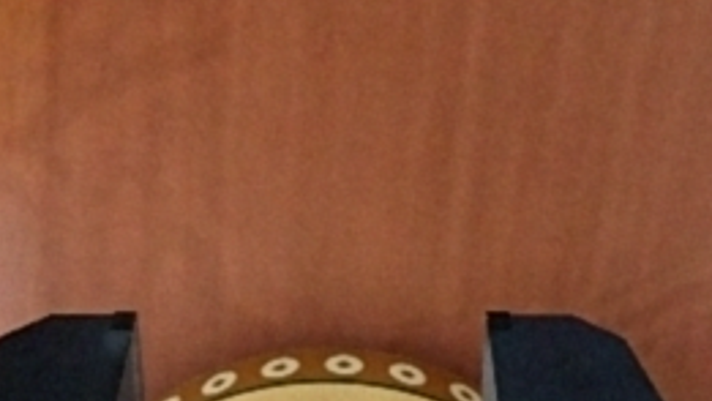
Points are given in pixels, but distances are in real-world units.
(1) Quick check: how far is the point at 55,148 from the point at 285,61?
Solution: ~27 mm
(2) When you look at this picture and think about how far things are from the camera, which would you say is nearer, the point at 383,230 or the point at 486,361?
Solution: the point at 486,361
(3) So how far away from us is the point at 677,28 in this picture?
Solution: ~161 mm
